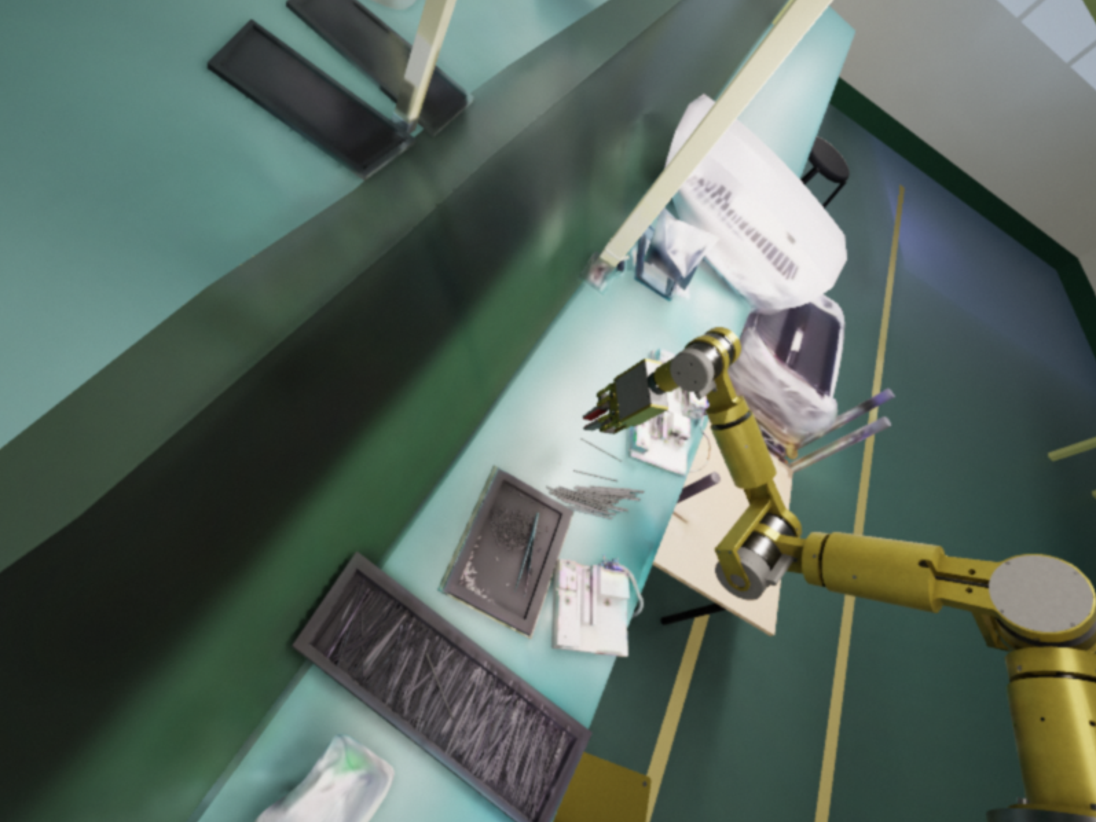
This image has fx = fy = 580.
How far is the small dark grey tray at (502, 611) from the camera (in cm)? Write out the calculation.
Physical span ≈ 25.7 cm
Edges: (484, 614), (540, 490)
Span in the image = √((540 - 484)² + (614 - 490)²) = 136 px
Depth = focal length · physical span / span in the image = 580 · 25.7 / 136 = 109.6 cm
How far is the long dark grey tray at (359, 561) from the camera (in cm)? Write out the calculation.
Physical span ≈ 48.2 cm
Edges: (324, 599), (567, 788)
Span in the image = √((567 - 324)² + (788 - 599)²) = 308 px
Depth = focal length · physical span / span in the image = 580 · 48.2 / 308 = 90.8 cm
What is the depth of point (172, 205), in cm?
106.0
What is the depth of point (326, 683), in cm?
84.6
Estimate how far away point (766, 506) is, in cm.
88.8
